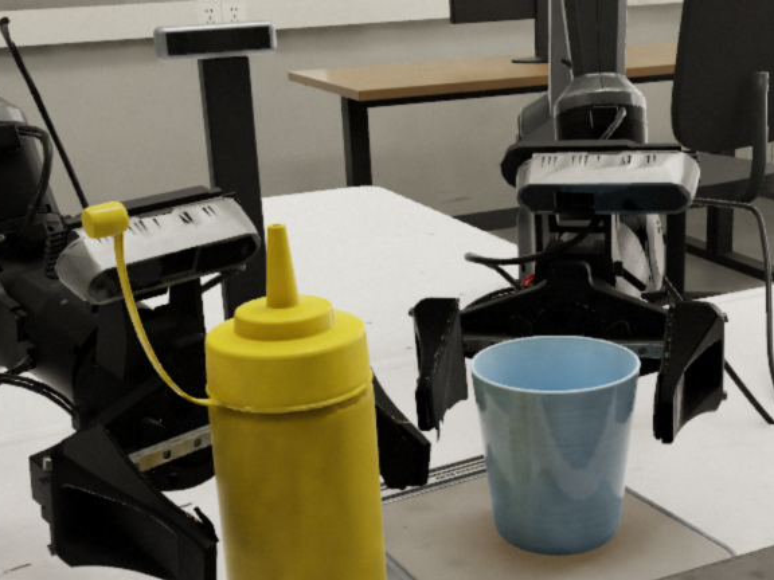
Prompt: Distance, the yellow squeeze bottle cap at <325, 360> to the light blue cup at <554, 424>?
Response: Roughly 12.0 centimetres

Prompt: How wide does the light blue cup at <554, 424> measure?
Response: Roughly 6.4 centimetres

Prompt: Say which is more distant from the camera: the light blue cup at <554, 424> or the yellow squeeze bottle cap at <325, 360>.
Response: The light blue cup

Prompt: How long is the light blue cup at <554, 424> please?
Response: Roughly 10.4 centimetres

